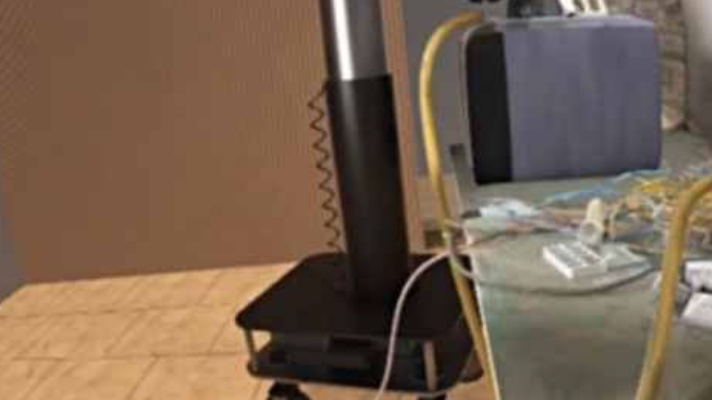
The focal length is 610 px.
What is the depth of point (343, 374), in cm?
151.3
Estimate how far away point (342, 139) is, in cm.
144.2
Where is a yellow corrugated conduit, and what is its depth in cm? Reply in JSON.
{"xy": [429, 139], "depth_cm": 126.4}
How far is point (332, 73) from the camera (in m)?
1.406
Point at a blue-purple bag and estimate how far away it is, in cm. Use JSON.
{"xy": [509, 85], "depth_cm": 128.4}
